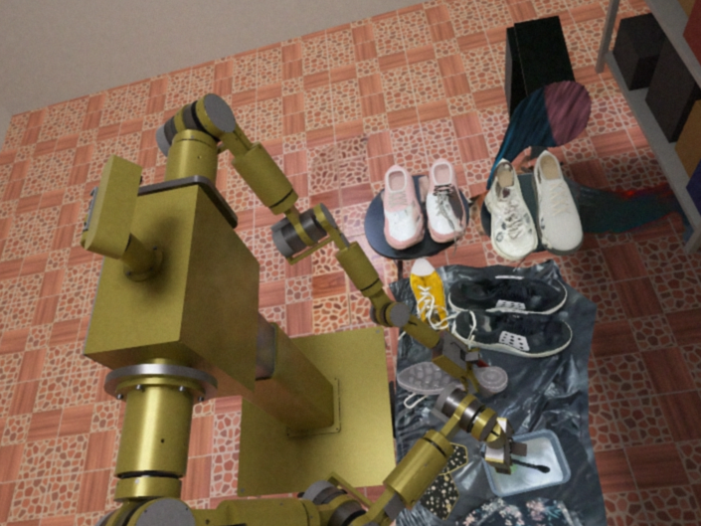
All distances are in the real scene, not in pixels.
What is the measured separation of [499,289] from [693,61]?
1023 millimetres

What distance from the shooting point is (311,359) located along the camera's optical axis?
1.749 m

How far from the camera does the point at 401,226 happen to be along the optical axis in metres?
1.628

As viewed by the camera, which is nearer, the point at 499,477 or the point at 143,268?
the point at 143,268

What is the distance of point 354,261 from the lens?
124.3cm

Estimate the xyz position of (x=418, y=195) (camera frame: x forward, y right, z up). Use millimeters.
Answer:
(1764, 231, 231)

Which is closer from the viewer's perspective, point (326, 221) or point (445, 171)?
point (326, 221)

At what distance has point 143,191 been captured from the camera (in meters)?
0.965

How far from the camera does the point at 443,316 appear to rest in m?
1.535

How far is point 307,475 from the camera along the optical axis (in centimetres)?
156.5

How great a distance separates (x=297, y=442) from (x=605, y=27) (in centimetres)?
211.6

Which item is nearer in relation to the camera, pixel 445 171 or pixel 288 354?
pixel 288 354

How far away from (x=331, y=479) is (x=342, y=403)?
676mm

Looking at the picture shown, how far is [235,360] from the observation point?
0.948 m

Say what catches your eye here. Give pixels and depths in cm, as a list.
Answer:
- cream sneaker (563, 218): 150.6 cm
- black sneaker (557, 335): 142.6 cm

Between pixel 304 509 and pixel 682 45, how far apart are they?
185.5 centimetres

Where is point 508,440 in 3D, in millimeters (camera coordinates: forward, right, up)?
(1113, 342, -384)

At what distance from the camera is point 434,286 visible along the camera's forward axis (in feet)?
5.218
